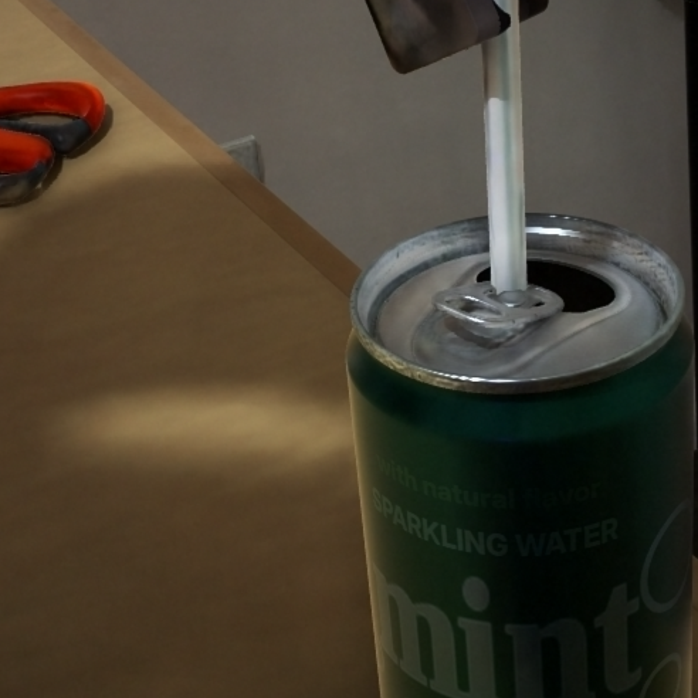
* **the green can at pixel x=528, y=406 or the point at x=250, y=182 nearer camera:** the green can at pixel x=528, y=406
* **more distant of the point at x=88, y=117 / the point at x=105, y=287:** the point at x=88, y=117
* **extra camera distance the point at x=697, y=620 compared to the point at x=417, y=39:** 10.5 centimetres
